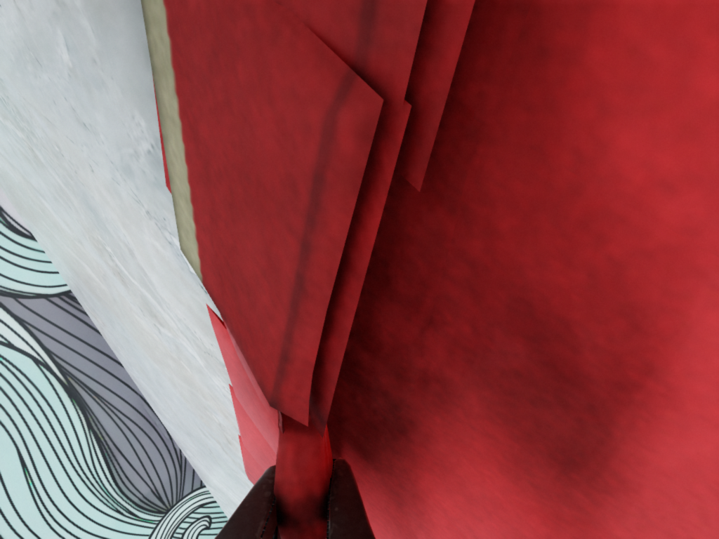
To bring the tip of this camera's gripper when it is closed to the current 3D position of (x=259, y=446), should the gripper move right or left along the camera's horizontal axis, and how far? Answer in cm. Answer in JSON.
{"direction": "left", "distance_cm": 3.9}

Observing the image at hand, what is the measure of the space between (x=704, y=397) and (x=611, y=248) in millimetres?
27

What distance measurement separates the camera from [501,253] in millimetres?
88

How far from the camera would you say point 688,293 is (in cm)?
6.9

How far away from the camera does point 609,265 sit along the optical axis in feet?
0.246

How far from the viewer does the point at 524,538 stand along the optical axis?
14.1 cm

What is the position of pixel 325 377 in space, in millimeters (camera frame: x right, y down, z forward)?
(-6, 20, 98)

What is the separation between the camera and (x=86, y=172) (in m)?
0.238

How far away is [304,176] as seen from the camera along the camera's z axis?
67 millimetres

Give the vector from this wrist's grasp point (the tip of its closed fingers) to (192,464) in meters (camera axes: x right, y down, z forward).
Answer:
(-0.182, 0.174, 0.476)

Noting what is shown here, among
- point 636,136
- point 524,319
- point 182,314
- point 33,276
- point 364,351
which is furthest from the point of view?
point 33,276

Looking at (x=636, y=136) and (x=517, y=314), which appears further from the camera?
(x=517, y=314)

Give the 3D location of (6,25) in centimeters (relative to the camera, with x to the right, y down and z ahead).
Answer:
(-13.4, -9.3, 19.9)

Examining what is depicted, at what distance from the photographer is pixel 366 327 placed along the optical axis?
0.131 metres

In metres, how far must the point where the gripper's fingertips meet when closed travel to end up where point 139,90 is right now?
0.121

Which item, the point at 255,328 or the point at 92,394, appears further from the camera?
the point at 92,394

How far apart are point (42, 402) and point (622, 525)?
21.62 inches

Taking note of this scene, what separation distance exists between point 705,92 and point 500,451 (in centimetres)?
9.2

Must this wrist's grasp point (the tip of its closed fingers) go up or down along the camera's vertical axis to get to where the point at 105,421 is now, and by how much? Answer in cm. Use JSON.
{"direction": "down", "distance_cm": 11.1}

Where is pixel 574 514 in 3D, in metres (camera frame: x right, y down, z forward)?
(0.049, 0.056, 0.118)

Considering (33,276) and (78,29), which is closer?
(78,29)

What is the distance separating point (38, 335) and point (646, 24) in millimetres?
557

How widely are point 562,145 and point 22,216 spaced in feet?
1.526

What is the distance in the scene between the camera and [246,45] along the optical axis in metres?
0.069

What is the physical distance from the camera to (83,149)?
0.724 feet

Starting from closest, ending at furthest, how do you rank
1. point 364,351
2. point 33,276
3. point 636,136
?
point 636,136 < point 364,351 < point 33,276

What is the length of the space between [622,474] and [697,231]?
57mm
